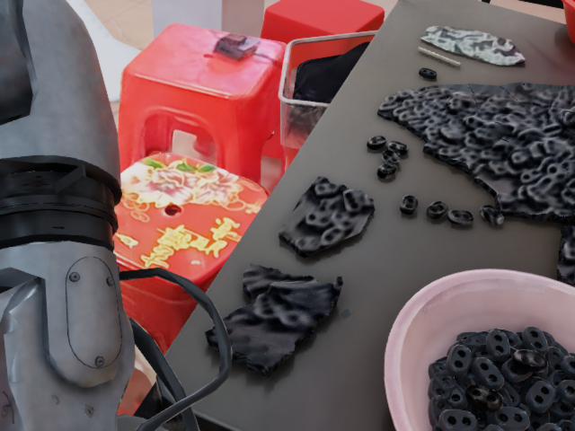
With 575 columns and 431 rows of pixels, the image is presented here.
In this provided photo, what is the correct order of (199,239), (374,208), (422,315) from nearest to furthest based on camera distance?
(422,315), (374,208), (199,239)

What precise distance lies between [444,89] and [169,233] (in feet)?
1.429

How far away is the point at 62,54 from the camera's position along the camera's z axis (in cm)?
24.3

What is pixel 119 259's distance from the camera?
2.524 feet

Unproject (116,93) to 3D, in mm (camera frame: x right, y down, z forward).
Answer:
(-580, -412, 1872)

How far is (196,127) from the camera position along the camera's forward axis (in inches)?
45.30

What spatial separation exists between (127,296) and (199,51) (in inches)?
26.00

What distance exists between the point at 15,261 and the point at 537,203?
41.8 centimetres

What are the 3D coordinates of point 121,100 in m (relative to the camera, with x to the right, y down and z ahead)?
(-0.351, -0.245, 1.172)

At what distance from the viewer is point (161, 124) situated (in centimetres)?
117.1

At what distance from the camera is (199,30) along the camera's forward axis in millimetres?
1317

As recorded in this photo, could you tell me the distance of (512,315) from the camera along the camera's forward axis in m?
0.378

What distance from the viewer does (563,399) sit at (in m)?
0.333

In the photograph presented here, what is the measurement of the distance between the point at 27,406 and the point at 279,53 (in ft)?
3.854

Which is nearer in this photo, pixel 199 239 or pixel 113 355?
pixel 113 355

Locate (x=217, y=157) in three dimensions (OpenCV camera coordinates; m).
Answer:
(-0.148, -0.123, 1.173)

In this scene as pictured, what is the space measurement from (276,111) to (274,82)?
0.072 metres

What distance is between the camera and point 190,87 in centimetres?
112.4

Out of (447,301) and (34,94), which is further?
(447,301)

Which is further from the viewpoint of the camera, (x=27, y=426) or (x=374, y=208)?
(x=374, y=208)

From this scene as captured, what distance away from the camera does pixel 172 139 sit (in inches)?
46.57

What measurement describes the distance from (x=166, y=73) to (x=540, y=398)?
1.007 m

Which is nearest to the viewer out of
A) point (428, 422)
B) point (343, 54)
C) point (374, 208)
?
point (428, 422)
